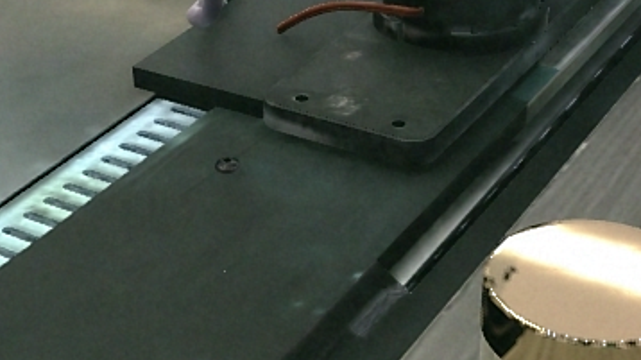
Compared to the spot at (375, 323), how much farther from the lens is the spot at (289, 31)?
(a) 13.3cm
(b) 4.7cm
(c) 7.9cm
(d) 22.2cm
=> a
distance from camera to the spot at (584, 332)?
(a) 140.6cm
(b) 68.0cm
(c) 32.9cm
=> c
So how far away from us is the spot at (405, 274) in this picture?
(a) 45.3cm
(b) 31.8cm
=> a
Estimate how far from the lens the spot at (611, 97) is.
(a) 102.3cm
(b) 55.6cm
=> b
